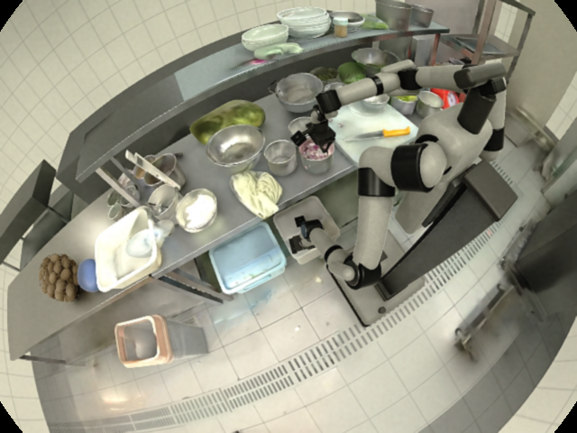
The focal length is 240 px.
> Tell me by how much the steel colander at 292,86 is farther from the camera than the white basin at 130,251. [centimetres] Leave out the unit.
36.1
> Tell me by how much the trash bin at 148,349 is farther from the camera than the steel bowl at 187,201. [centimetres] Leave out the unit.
26.3
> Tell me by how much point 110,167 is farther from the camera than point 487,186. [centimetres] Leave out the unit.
129.2
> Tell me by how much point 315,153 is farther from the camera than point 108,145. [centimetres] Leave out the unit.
30.1
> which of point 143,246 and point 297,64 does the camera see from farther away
point 297,64
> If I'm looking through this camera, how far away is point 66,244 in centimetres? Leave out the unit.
96.3
